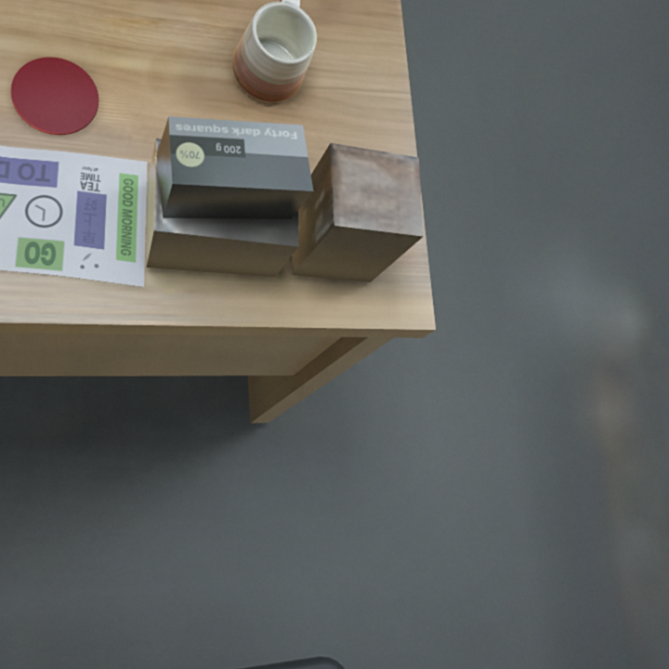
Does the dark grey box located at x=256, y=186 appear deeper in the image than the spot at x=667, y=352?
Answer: no
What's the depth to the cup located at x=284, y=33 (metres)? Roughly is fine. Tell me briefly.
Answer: Estimated at 1.02 metres.
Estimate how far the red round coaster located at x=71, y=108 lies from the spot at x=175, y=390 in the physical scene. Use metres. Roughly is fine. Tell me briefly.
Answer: 0.79 metres
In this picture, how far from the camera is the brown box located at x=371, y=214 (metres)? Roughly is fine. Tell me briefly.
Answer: Somewhere near 0.86 metres.
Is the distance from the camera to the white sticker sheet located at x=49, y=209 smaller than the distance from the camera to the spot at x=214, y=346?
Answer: yes
